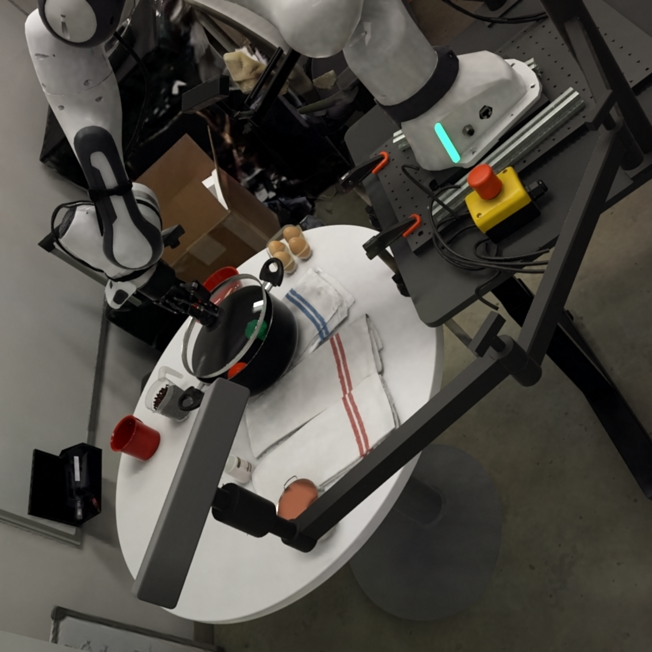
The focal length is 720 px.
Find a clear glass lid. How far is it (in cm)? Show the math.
Pixel: (239, 293)
Opposite edges: (194, 376), (254, 276)
Apparent size = √((254 - 194)² + (376 - 276)²) = 117 px
Actual size ≈ 24.2 cm
Distance = focal length × actual size / apparent size = 720 × 24.2 / 117 = 148.9 cm
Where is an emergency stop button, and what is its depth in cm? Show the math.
Pixel: (484, 182)
Opposite edges: (474, 168), (495, 196)
Apparent size = √((495 - 474)² + (196 - 168)²) = 35 px
Actual size ≈ 4.8 cm
Distance = focal length × actual size / apparent size = 720 × 4.8 / 35 = 98.7 cm
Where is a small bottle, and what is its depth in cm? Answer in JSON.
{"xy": [244, 467], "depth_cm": 143.1}
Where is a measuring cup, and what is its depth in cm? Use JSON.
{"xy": [168, 410], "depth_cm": 165.6}
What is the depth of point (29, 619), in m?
1.815
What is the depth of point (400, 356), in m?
1.348
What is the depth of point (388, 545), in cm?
200.9
